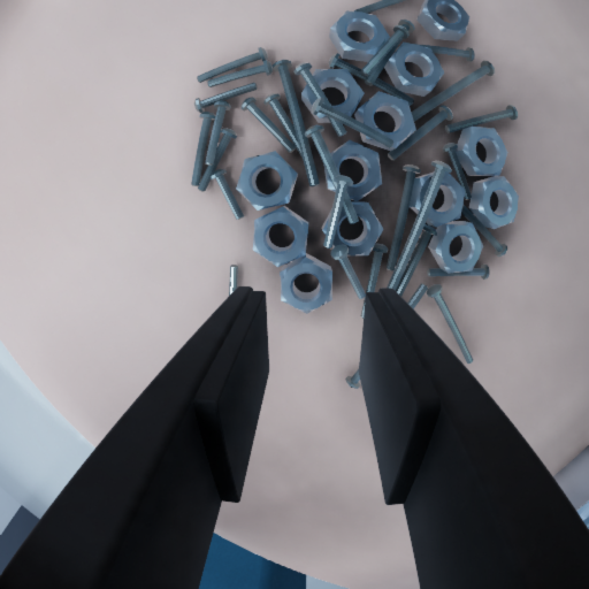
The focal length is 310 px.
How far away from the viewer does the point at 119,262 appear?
11.4 cm

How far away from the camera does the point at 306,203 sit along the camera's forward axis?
0.341 ft

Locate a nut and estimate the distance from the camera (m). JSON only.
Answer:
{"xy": [323, 290], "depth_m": 0.104}

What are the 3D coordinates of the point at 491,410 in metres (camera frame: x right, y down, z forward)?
(0.022, 0.013, 0.028)

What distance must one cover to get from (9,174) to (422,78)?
0.193 meters

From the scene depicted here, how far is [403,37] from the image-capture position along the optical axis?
2.96 inches

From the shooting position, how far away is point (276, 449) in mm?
143

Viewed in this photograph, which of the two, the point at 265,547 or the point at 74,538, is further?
the point at 265,547

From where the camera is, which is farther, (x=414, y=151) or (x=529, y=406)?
(x=529, y=406)

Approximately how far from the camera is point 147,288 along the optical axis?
117 millimetres

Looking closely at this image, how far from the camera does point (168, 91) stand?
91 mm

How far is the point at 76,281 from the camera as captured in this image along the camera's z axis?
0.387 ft

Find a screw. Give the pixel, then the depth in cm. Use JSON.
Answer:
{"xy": [282, 66], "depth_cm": 8.3}

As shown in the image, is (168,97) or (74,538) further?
(168,97)

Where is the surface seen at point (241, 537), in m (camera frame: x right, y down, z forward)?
(-0.042, 0.189, 0.182)

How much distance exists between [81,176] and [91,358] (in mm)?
90

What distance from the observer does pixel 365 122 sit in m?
0.085

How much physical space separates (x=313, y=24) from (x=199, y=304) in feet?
0.387

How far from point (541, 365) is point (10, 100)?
1.036ft
